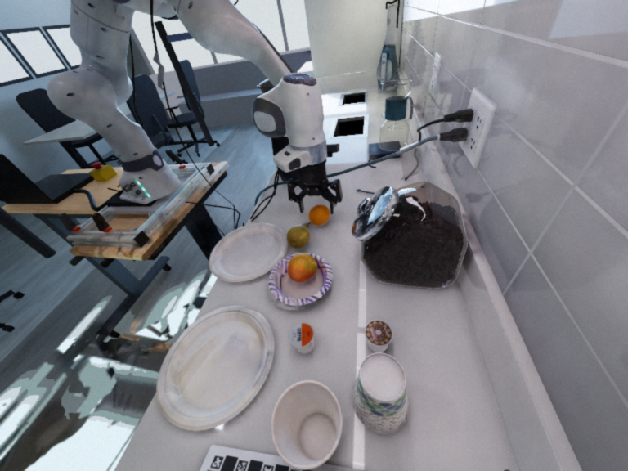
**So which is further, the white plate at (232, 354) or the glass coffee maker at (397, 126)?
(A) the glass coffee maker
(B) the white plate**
(A) the glass coffee maker

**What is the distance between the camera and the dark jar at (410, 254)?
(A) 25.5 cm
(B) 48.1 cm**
(B) 48.1 cm

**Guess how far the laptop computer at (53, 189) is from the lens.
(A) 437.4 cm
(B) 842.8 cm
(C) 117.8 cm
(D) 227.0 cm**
(C) 117.8 cm

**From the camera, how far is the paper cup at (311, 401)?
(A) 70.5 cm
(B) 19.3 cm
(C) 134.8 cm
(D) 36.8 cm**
(D) 36.8 cm

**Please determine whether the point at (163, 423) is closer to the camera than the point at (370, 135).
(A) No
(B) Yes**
(B) Yes

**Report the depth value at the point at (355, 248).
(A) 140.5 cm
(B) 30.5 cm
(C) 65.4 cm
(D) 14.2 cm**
(C) 65.4 cm

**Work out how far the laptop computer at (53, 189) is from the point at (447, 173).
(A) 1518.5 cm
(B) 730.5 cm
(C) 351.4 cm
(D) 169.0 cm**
(D) 169.0 cm

